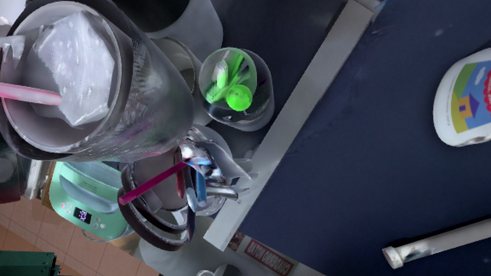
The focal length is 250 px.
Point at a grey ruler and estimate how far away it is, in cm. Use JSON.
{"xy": [310, 83], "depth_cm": 29.1}
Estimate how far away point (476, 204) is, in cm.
26.4
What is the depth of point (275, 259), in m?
0.661
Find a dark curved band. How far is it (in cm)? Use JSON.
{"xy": [162, 227], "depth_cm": 23.4}
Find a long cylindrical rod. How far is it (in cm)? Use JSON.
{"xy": [465, 236], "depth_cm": 25.5}
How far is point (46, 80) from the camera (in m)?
0.148
